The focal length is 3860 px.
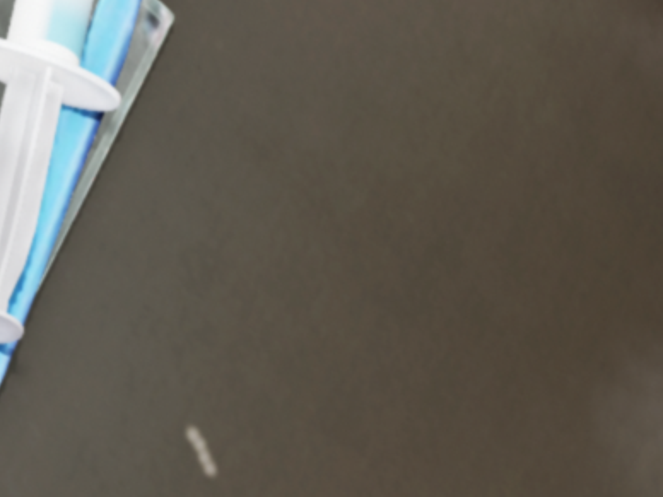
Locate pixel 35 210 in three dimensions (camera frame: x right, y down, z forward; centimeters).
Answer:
(-6.5, -0.8, 84.2)

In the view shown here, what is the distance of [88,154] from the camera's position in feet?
2.85

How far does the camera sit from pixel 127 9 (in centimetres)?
88.4

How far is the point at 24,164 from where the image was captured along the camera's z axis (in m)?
0.84

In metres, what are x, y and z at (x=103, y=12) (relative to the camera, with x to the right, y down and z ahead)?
(-0.052, -0.054, 0.880)

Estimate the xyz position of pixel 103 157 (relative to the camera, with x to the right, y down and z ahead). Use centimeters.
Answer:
(-5.2, -2.0, 87.4)

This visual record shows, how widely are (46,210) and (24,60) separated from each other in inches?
1.36

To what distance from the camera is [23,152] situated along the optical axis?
0.84m

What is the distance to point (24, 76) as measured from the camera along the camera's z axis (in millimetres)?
851

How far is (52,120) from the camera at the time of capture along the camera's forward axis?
0.85 meters

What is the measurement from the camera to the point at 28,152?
839 millimetres

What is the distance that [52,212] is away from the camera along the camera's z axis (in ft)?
2.81

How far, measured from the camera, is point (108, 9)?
88.1 centimetres
